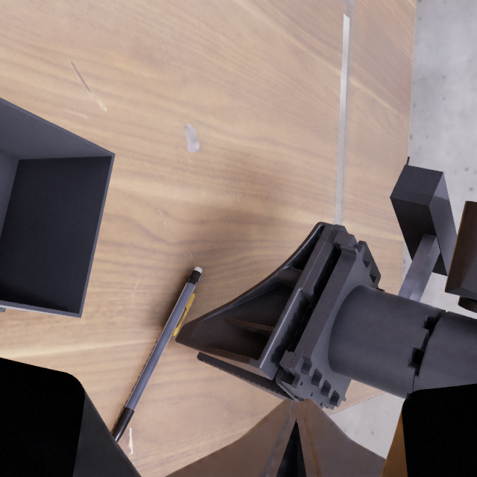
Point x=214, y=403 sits 42.5 centimeters from the gripper's fingertips.
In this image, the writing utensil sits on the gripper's left.
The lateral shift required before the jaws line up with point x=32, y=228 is 14.2 centimeters to the left.
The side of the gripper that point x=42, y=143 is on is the left.
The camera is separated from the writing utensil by 47.6 centimeters.
